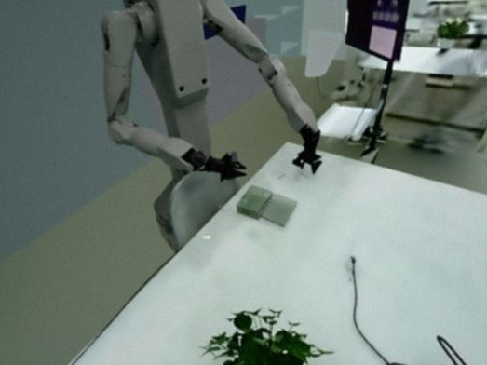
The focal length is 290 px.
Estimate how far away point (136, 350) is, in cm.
91.3
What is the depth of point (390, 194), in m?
1.349
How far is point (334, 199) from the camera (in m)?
1.357
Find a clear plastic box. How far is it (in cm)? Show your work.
Position in the image: (258, 206)
Edges: (241, 197), (290, 215)
Size in pixels = sqrt((290 - 241)^2 + (215 - 197)^2) = 52 px
Physical size ≈ 23.9 cm
Depth = focal length * physical size / size in pixels = 290 * 23.9 / 52 = 133.3 cm
